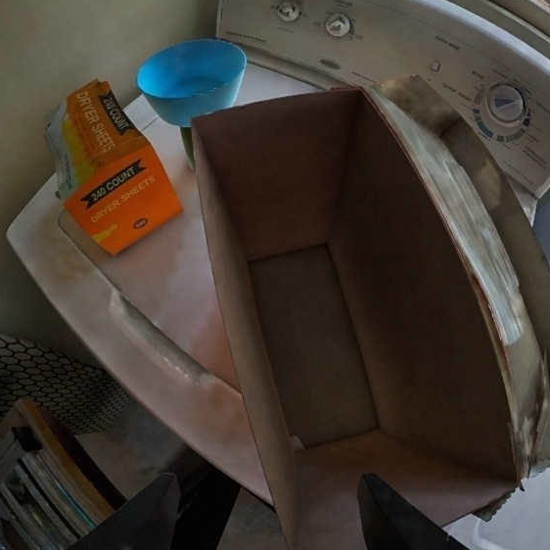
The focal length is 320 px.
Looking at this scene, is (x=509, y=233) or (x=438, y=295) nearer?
(x=438, y=295)

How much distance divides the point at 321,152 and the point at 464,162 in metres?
0.12

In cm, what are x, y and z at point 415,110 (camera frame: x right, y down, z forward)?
(10.2, -11.8, 19.1)

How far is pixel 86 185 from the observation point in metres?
0.25

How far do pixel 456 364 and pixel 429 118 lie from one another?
0.581 feet

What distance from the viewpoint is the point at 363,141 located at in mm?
180

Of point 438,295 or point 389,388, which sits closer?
point 438,295

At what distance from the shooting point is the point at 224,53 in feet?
0.96

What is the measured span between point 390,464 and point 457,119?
26.4 centimetres

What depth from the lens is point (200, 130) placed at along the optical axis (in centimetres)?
16.5

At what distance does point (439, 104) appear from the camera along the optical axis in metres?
0.19

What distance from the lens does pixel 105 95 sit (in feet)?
0.98

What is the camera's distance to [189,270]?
35.4cm

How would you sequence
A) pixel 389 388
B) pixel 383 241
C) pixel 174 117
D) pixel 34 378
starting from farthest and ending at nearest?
pixel 34 378 > pixel 174 117 > pixel 389 388 > pixel 383 241

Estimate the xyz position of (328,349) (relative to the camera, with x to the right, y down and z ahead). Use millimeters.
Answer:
(55, 78, 318)

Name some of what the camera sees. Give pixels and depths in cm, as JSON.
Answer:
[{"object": "blue bowl", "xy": [195, 72], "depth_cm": 31.8}, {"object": "washer dial", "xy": [504, 100], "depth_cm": 31.5}]

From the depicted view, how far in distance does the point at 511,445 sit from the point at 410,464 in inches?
3.45

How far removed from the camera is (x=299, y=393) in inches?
12.01
